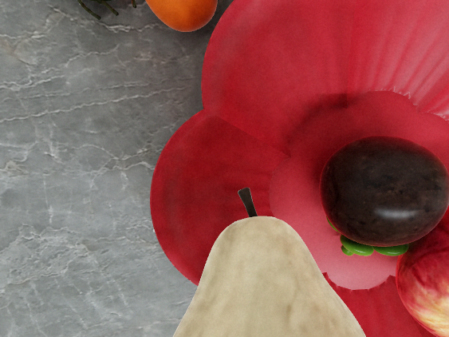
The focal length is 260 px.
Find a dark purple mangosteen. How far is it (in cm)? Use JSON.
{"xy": [385, 172], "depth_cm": 11.3}
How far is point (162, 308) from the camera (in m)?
0.190
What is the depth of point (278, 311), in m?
0.065
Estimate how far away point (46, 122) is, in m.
0.163
